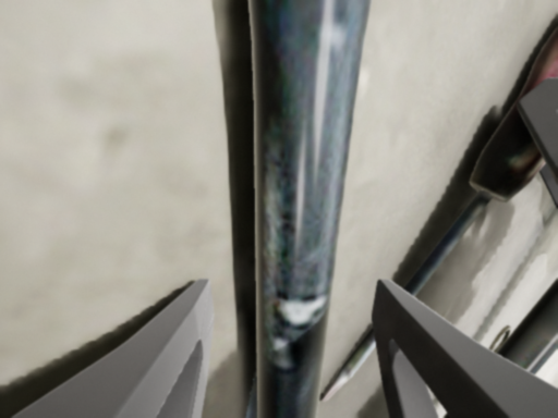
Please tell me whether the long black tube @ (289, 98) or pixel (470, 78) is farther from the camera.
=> pixel (470, 78)
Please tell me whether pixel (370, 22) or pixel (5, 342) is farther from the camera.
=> pixel (370, 22)
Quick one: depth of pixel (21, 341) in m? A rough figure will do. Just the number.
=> 0.08
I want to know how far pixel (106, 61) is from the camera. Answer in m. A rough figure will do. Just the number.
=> 0.07
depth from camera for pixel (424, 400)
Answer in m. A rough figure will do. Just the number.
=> 0.08
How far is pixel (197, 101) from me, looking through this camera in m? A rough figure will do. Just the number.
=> 0.08
